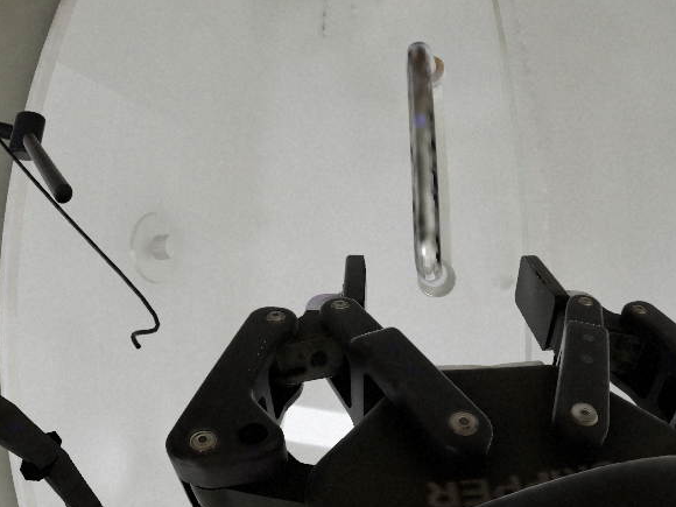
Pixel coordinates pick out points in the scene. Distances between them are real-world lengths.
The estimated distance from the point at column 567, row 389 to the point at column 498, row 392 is 16 millimetres.
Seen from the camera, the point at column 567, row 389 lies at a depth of 76 millimetres.
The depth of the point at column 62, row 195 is 275 millimetres.
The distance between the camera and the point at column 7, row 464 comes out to 538 millimetres.
